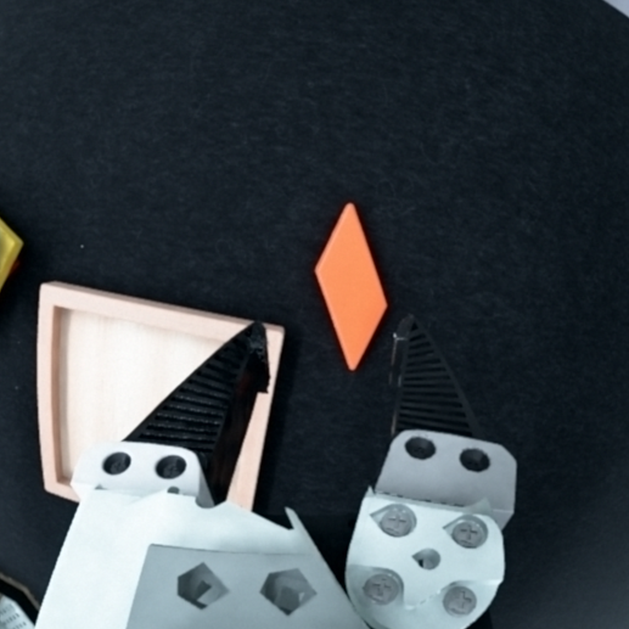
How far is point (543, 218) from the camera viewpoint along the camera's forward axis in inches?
7.22

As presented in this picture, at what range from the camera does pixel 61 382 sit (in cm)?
18.2

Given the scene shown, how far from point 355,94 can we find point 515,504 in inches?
9.86

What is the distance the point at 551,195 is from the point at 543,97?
55 mm

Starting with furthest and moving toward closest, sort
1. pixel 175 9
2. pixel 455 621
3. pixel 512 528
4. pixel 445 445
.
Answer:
1. pixel 512 528
2. pixel 175 9
3. pixel 445 445
4. pixel 455 621

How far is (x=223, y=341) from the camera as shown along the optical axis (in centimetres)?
17.4

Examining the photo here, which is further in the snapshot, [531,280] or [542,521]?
[542,521]

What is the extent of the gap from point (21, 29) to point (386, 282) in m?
0.26

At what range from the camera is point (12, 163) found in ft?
0.54

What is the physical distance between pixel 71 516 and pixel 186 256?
183 mm

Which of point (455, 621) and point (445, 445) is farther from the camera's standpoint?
point (445, 445)

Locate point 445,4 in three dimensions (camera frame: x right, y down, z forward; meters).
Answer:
(0.069, -0.163, 0.161)

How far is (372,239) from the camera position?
0.595 feet

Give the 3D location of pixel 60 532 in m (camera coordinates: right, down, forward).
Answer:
(-0.168, 0.144, 0.203)

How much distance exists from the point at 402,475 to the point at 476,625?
0.03 meters

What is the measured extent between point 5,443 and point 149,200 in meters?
0.18

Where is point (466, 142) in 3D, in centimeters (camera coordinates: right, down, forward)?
(7.4, -8.3, 17.5)

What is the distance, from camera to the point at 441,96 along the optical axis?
0.17 meters

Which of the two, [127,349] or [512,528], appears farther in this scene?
[512,528]

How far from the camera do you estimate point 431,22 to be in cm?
16.3

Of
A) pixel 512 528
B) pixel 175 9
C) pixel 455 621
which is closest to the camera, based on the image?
pixel 455 621

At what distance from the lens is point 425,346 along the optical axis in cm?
10.7

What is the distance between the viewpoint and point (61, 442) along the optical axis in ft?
0.61
